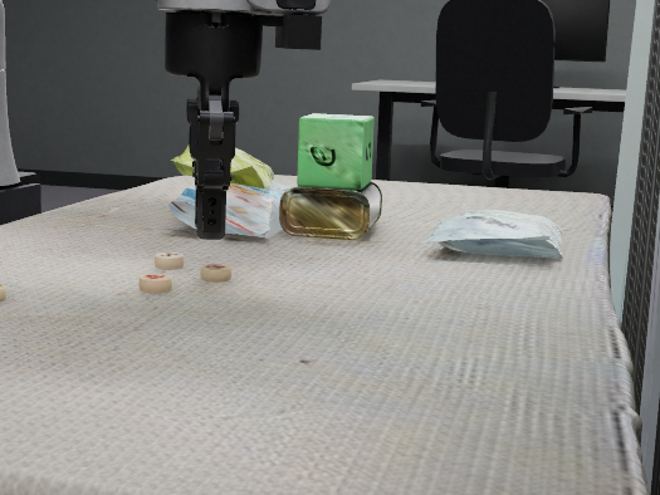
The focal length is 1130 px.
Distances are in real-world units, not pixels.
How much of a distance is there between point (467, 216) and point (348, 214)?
0.380 ft

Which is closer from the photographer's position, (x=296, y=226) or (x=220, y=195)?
(x=220, y=195)

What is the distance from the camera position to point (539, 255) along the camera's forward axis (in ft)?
3.457

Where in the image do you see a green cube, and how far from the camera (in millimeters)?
(331, 151), 1110 millimeters

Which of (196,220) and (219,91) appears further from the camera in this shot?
(196,220)

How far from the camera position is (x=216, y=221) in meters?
0.868

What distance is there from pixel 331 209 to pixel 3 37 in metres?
0.530

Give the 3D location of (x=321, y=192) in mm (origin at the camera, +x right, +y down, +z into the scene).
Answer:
(-9, -54, 1113)

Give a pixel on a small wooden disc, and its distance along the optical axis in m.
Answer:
(218, 270), 0.894 m

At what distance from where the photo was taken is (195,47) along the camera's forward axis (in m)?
0.839

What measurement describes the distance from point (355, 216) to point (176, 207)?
0.581 feet

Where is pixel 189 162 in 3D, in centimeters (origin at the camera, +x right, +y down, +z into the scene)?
(-14.3, -8.6, 114.3)

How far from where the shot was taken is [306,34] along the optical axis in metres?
0.839

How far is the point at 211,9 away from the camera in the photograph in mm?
827

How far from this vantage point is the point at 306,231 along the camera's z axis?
44.20 inches

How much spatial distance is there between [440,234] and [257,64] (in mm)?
276

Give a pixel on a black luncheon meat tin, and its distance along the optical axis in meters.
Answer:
[309,217], 1.119 meters

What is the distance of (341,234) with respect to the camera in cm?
111.7

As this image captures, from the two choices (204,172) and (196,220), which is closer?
(204,172)

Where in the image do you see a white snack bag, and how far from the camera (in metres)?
(546, 233), 1.078 metres

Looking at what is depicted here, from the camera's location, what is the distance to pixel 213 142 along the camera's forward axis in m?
0.833
